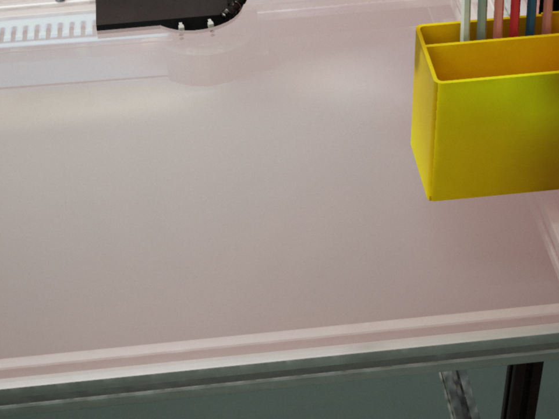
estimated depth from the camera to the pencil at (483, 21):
39 inches.
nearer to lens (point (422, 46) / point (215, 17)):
Point (422, 46).
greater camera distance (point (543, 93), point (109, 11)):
Point (109, 11).
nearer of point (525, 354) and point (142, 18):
Point (525, 354).
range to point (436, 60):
39 inches.
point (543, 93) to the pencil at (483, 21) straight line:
3 inches.
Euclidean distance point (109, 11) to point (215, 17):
4 inches.
